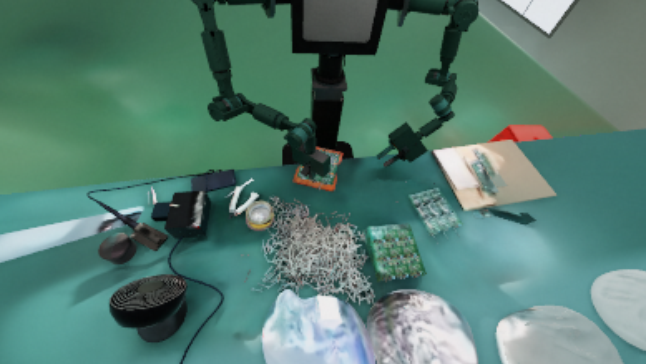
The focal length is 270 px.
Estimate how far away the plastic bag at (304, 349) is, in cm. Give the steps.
True span ≈ 32.2 cm
Edge pixels: (262, 349), (373, 349)
Span in the image = 373 − 262 = 111 px
Depth = focal length × true span / span in the image = 270 × 32.2 / 111 = 78.3 cm
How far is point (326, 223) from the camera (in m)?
1.048
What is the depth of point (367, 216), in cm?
108.1
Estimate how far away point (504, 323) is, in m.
0.862
